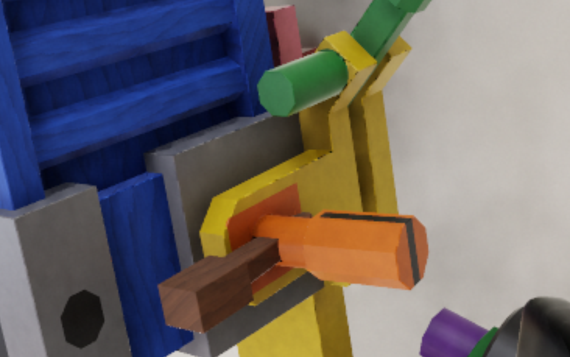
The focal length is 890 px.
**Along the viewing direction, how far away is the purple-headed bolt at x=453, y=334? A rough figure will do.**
Depth: 0.36 metres.

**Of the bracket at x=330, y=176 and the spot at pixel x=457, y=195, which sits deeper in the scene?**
The spot at pixel x=457, y=195 is deeper.

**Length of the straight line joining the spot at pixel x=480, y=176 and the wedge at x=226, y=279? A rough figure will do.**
I get 0.19 metres.

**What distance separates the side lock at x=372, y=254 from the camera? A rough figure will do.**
Roughly 0.24 metres from the viewpoint.

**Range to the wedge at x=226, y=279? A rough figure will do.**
Close to 0.24 metres.

